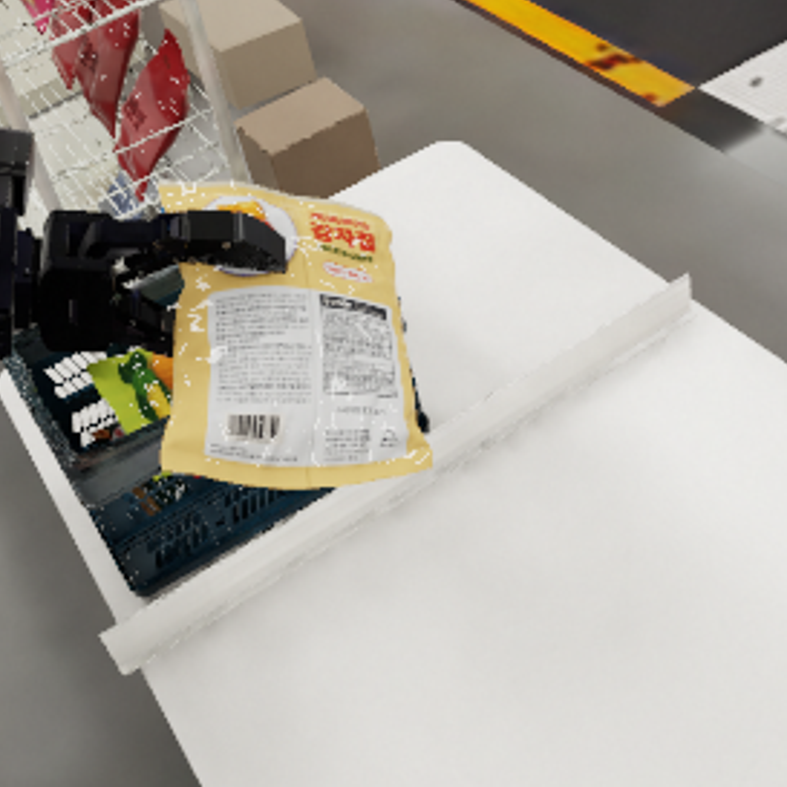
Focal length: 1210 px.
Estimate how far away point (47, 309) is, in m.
0.79
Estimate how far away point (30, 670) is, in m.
1.96
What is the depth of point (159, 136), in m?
1.64
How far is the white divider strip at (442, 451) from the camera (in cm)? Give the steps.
Physical size ~ 59.9 cm
Opposite edges: (112, 655), (691, 298)
Size in pixels = sqrt((691 - 112)**2 + (655 - 298)**2) = 680 px
Distance from the camera = focal length * physical size / size in pixels = 1210 * 59.9 / 680 = 106.6 cm
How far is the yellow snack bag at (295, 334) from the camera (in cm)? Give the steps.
Physical size ~ 15.6 cm
Opposite edges: (173, 336), (402, 334)
Size in pixels = sqrt((402 - 173)**2 + (336 - 334)**2) = 229 px
Distance from the camera = focal length * physical size / size in pixels = 1210 * 15.6 / 229 = 82.4 cm
